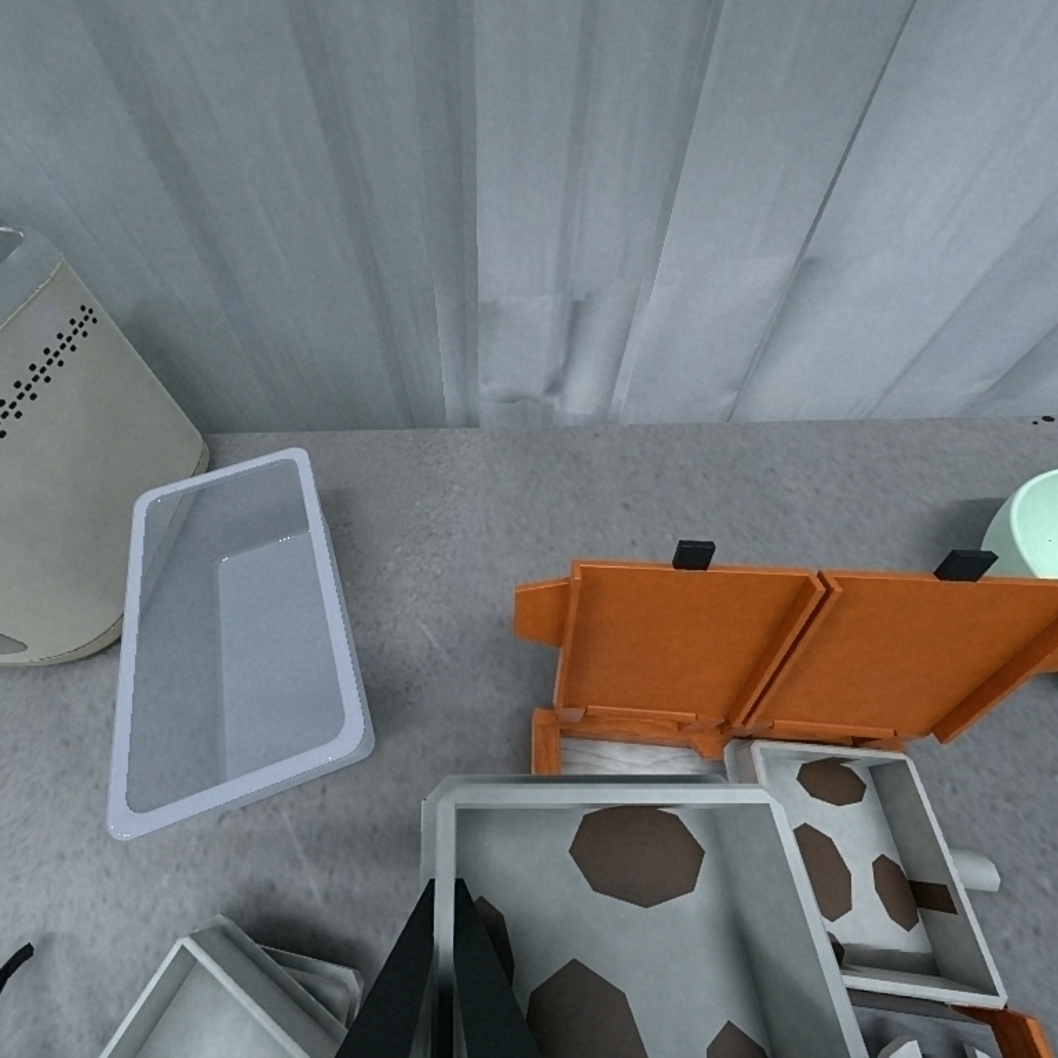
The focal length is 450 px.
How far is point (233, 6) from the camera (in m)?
0.199
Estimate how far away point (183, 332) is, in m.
0.335
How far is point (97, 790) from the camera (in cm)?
24.6
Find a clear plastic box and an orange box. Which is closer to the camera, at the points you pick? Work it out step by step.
Clear plastic box: pixel (207, 715), depth: about 24.8 cm
Orange box: pixel (659, 693), depth: about 18.2 cm
Compare the depths: 18.2 < 24.8
Closer: orange box
